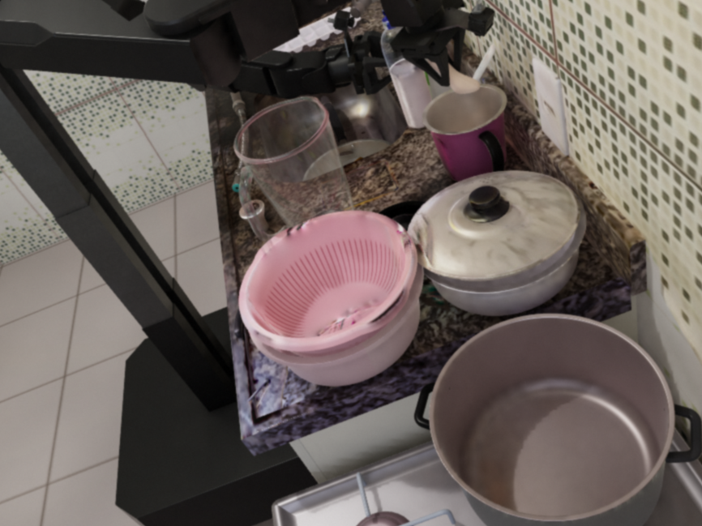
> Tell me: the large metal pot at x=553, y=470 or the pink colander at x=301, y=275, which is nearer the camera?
The large metal pot
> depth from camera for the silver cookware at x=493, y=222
79.1 centimetres
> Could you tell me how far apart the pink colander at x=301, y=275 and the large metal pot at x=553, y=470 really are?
40.1 centimetres
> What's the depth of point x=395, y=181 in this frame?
108.7 centimetres
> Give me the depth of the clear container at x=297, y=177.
84.6 centimetres
